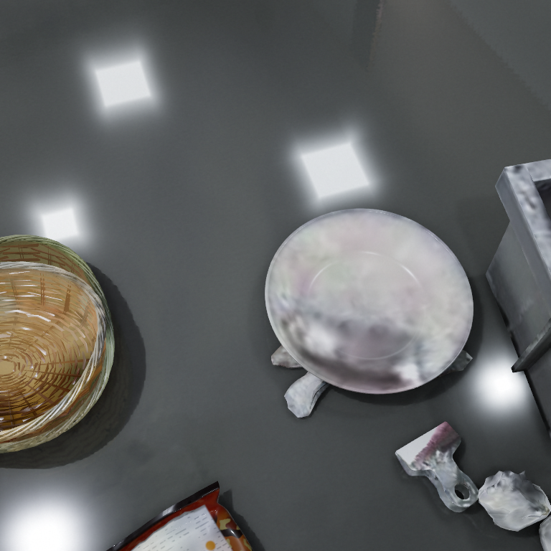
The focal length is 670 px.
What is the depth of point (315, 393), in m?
0.669
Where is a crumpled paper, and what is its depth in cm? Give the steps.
Pixel: (508, 495)
Edge pixels: (500, 527), (545, 495)
Size in the image = sqrt((545 - 500)**2 + (527 - 495)**2) = 55 px
True size ~ 4.9 cm
Distance from the camera = focal length * true size / size in the image = 670 * 4.9 / 55 = 59.7 cm
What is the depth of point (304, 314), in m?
0.710
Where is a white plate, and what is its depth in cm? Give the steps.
Pixel: (364, 307)
Edge pixels: (274, 254), (463, 348)
Size in the image = sqrt((463 - 274)**2 + (348 - 254)**2) = 211 px
True size ~ 21.4 cm
Distance from the camera = focal length * true size / size in the image = 670 * 21.4 / 211 = 68.0 cm
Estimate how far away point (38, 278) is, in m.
0.680
